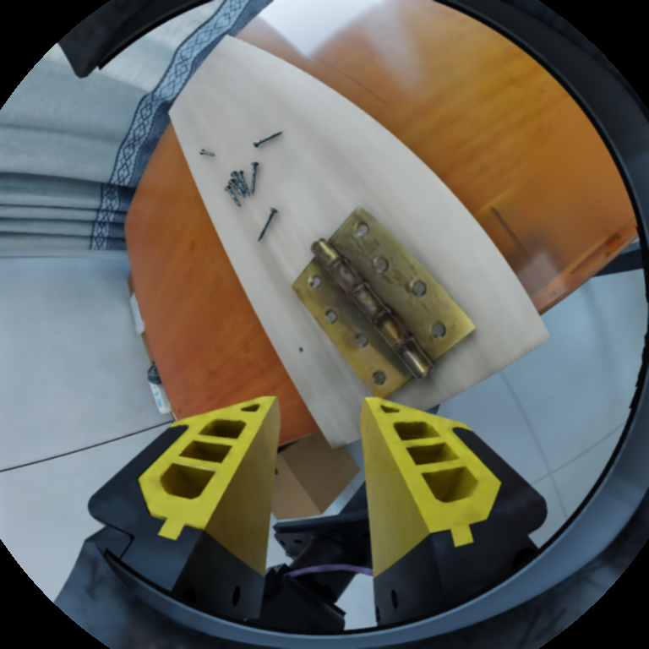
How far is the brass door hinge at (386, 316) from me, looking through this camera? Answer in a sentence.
That's 0.148m.
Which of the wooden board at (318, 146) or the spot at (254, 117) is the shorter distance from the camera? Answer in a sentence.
I'd say the wooden board at (318, 146).
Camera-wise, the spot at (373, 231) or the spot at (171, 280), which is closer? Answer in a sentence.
The nearer one is the spot at (373, 231).
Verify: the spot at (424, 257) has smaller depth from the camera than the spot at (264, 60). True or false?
true
